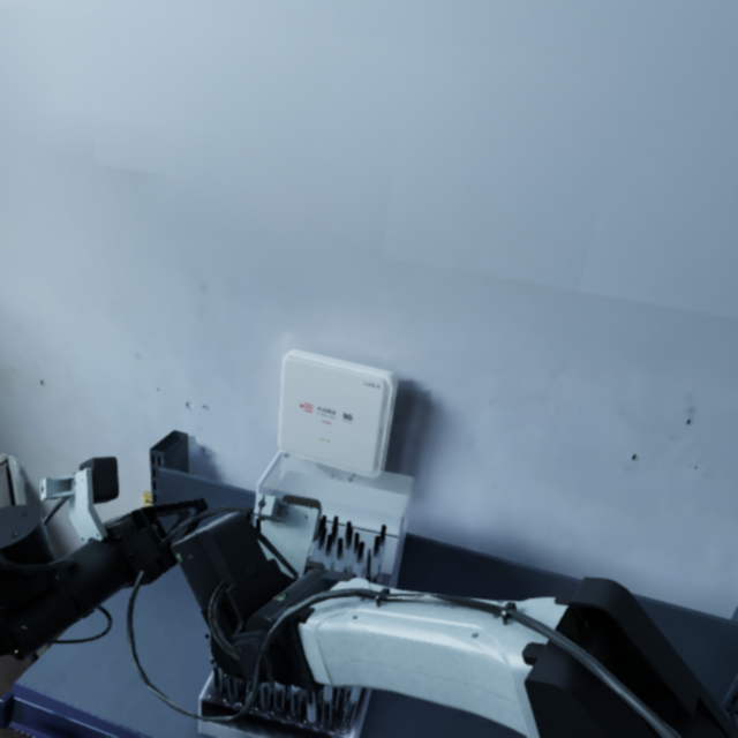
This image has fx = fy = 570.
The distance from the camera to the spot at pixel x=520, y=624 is 31.5 cm.
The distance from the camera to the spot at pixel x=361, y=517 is 73.2 cm.
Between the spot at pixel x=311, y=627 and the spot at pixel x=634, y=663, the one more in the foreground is the spot at pixel x=634, y=663.
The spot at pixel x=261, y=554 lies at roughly 47.7 cm from the camera.
